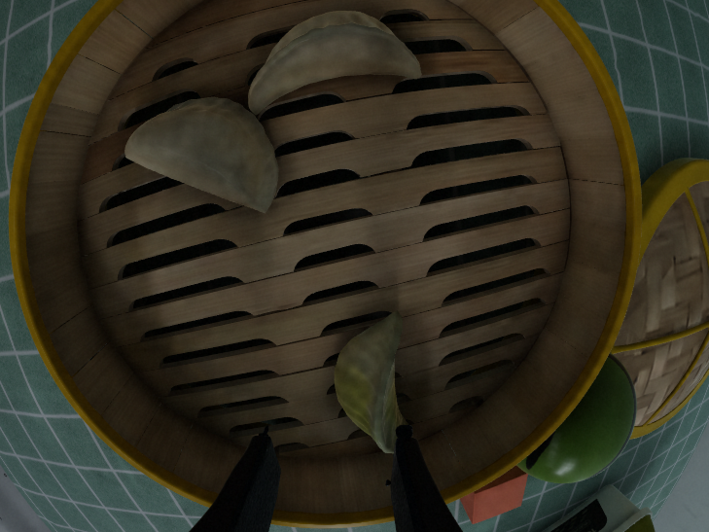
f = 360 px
Q: Give me the range from the camera to the bamboo steamer at (538, 377). Round it. Tell me briefly.
A: 14 centimetres or so.
Q: between pixel (584, 338) and pixel (59, 424) which is further from camera
Tell me briefly.
A: My answer is pixel (59, 424).
Q: What's nearer the camera in this picture, pixel (572, 145) or pixel (326, 100)? Tell me briefly.
A: I'd say pixel (572, 145).
Q: Say which is nearer to the lens: pixel (274, 479) or pixel (402, 149). Tell me briefly.
A: pixel (274, 479)
Q: How much distance separates the camera from pixel (64, 132)? Round it. Tell me briefly.
A: It's about 9 centimetres away.
Q: How long would a straight line from the bamboo steamer at (538, 377) to pixel (59, 424) be? Round it. Tell me briefly.
A: 29 centimetres
